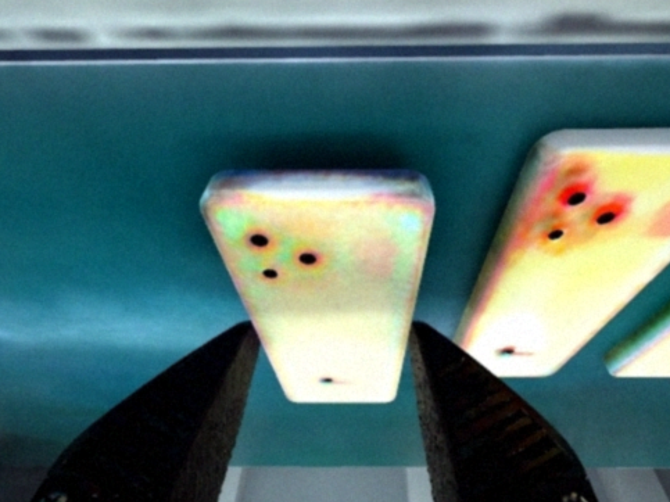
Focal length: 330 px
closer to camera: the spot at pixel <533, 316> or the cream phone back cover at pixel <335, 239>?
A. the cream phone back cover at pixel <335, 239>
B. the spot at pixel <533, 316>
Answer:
A.
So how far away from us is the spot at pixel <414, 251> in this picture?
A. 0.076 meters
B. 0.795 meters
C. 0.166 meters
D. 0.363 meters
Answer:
A.
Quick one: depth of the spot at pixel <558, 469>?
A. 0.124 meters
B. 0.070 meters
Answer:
B.
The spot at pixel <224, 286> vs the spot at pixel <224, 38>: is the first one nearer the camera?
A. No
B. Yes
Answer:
A.
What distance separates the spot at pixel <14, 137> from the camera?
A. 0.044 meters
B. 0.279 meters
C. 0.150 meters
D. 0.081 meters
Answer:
D.
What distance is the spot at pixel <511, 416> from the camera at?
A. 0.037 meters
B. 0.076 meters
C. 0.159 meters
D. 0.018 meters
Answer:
B.
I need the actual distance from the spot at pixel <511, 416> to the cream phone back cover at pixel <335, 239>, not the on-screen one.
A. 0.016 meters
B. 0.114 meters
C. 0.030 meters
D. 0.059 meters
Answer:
D.
